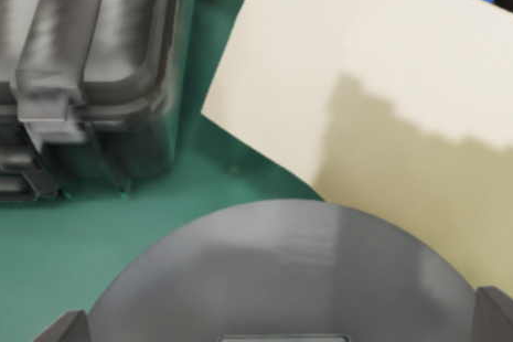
how much distance between gripper fingers and the spot at (57, 70)
Round it.
0.24 meters.
